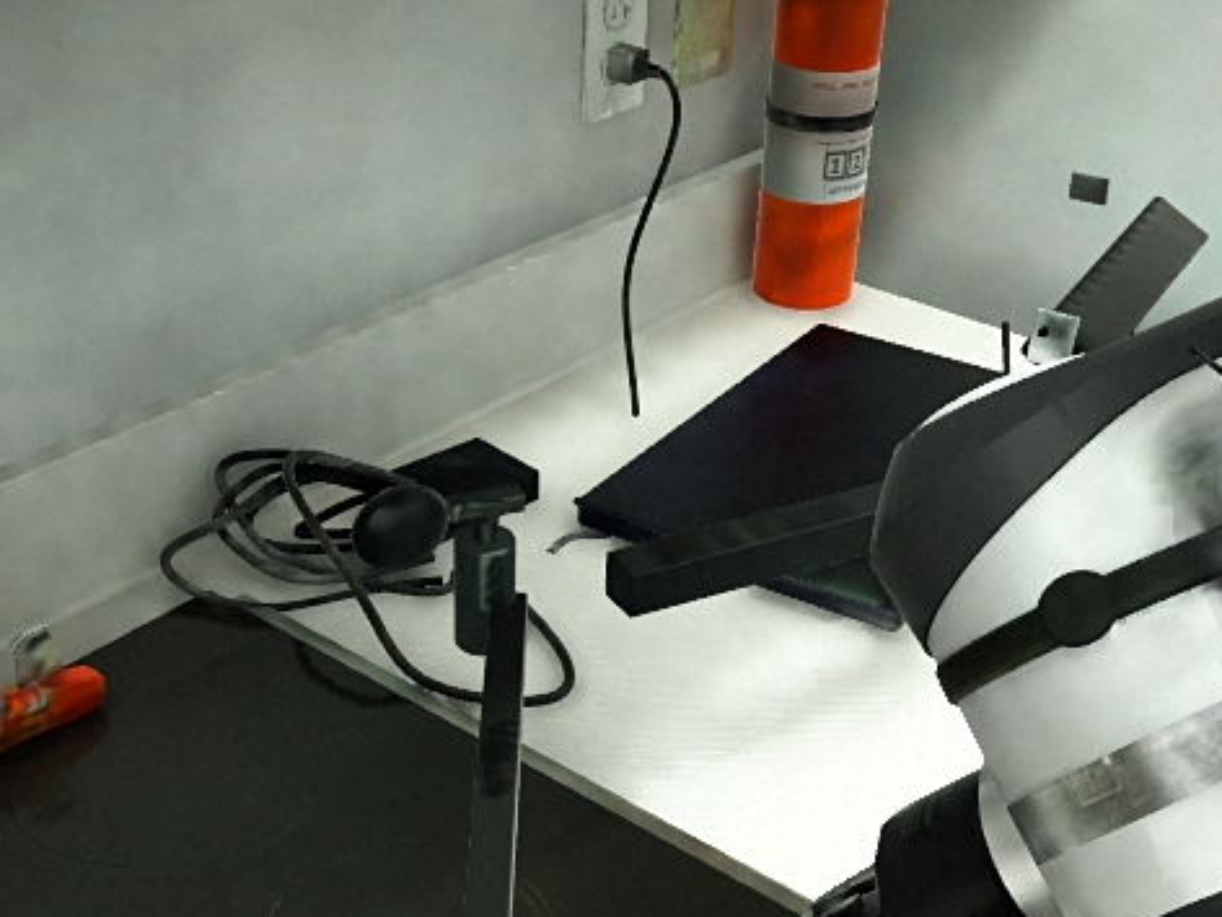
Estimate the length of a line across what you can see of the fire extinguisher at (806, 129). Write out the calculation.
True size ≈ 8.2 cm
Edges: (766, 126), (872, 136)
Apparent size = √((872 - 766)² + (136 - 126)²) = 106 px
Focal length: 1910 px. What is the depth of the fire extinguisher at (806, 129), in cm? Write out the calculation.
Distance from the camera = focal length · true size / apparent size = 1910 · 8.2 / 106 = 147.8 cm
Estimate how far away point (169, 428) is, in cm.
117.5
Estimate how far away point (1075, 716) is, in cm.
51.5
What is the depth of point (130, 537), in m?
1.186
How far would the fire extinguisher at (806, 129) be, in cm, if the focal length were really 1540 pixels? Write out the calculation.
Distance from the camera = focal length · true size / apparent size = 1540 · 8.2 / 106 = 119.1 cm
